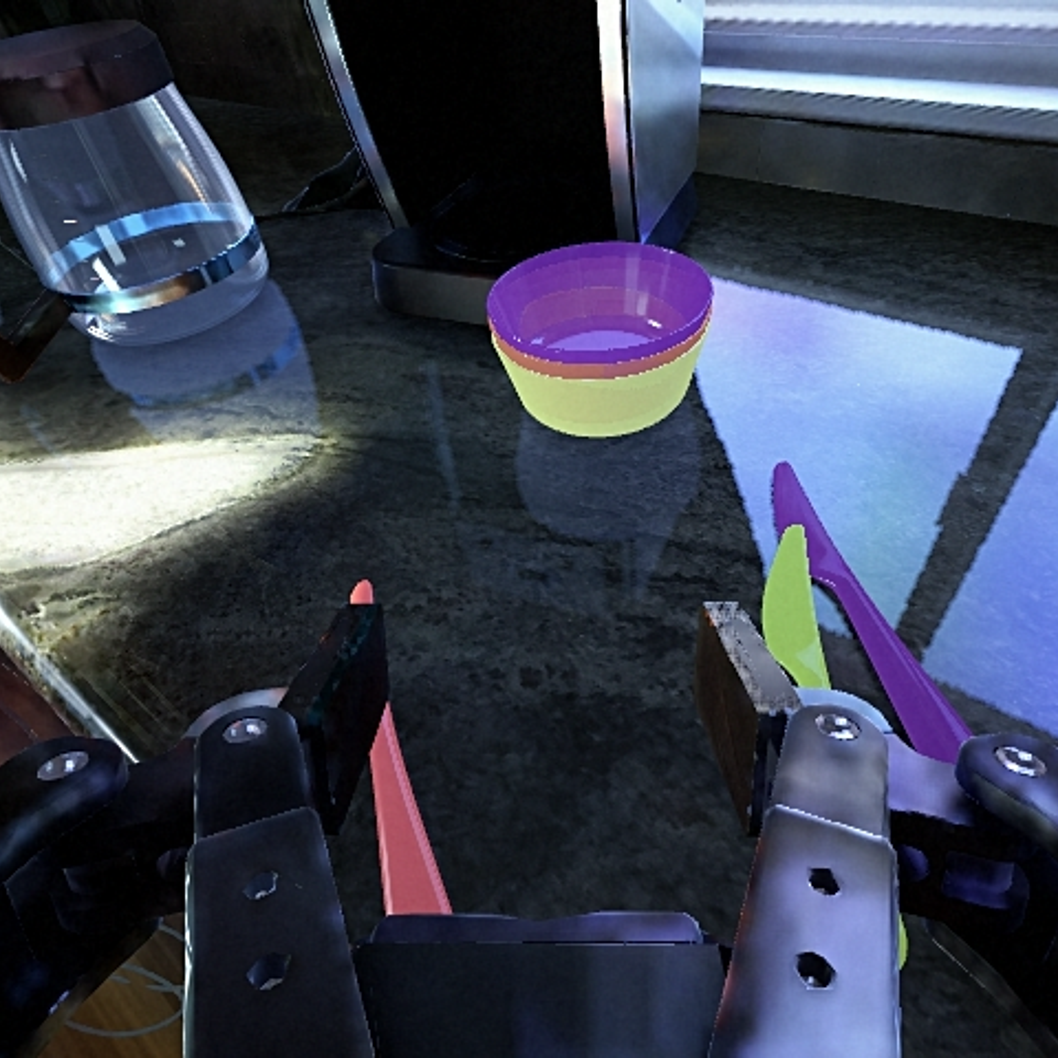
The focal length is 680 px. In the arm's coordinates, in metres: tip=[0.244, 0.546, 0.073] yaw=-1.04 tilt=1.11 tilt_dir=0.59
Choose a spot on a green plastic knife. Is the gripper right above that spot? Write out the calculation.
Green plastic knife: at (787, 616)
Where the gripper would land: (583, 851)
Error right in the image ≈ 0.087 m
Error up in the image ≈ 0.087 m
Image right, in the arm's axes = (cos(yaw), sin(yaw)) = (cos(-1.04), sin(-1.04)) = (0.506, -0.862)
Image up, in the arm's axes = (-sin(yaw), cos(yaw)) = (0.862, 0.506)
Move = error right × image right + error up × image up = 0.087 × (0.506, -0.862) + 0.087 × (0.862, 0.506) = (0.119, -0.031) m
New position = tip + move = (0.244, 0.546) + (0.119, -0.031) = (0.363, 0.515) m
Distance to move = √(0.119² + (-0.031)²) = 0.123 m
Lined up (within 0.02 m)? 0.123 ≥ 0.02, so no
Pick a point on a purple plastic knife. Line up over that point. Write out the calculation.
Purple plastic knife: at (915, 715)
Where the gripper would land: (583, 851)
Error right in the image ≈ 0.120 m
Error up in the image ≈ 0.041 m
Image right, in the arm's axes = (cos(yaw), sin(yaw)) = (cos(-1.04), sin(-1.04)) = (0.506, -0.862)
Image up, in the arm's axes = (-sin(yaw), cos(yaw)) = (0.862, 0.506)
Move = error right × image right + error up × image up = 0.120 × (0.506, -0.862) + 0.041 × (0.862, 0.506) = (0.096, -0.083) m
New position = tip + move = (0.244, 0.546) + (0.096, -0.083) = (0.340, 0.463) m
Distance to move = √(0.096² + (-0.083)²) = 0.127 m
Lined up already (within 0.02 m)? 0.127 ≥ 0.02, so no
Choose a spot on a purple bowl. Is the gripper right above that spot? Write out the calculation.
Purple bowl: at (560, 300)
Where the gripper would land: (583, 851)
Error right in the image ≈ -0.001 m
Error up in the image ≈ 0.307 m
Image right, in the arm's axes = (cos(yaw), sin(yaw)) = (cos(-1.04), sin(-1.04)) = (0.506, -0.862)
Image up, in the arm's axes = (-sin(yaw), cos(yaw)) = (0.862, 0.506)
Move = error right × image right + error up × image up = -0.001 × (0.506, -0.862) + 0.307 × (0.862, 0.506) = (0.264, 0.156) m
New position = tip + move = (0.244, 0.546) + (0.264, 0.156) = (0.508, 0.702) m
Distance to move = √(0.264² + 0.156²) = 0.307 m
Lined up (within 0.02 m)? 0.307 ≥ 0.02, so no
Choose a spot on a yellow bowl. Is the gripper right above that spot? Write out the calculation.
Yellow bowl: at (598, 402)
Where the gripper would land: (583, 851)
Error right in the image ≈ 0.017 m
Error up in the image ≈ 0.205 m
Image right, in the arm's axes = (cos(yaw), sin(yaw)) = (cos(-1.04), sin(-1.04)) = (0.506, -0.862)
Image up, in the arm's axes = (-sin(yaw), cos(yaw)) = (0.862, 0.506)
Move = error right × image right + error up × image up = 0.017 × (0.506, -0.862) + 0.205 × (0.862, 0.506) = (0.185, 0.089) m
New position = tip + move = (0.244, 0.546) + (0.185, 0.089) = (0.429, 0.635) m
Distance to move = √(0.185² + 0.089²) = 0.205 m
Lined up (within 0.02 m)? 0.205 ≥ 0.02, so no
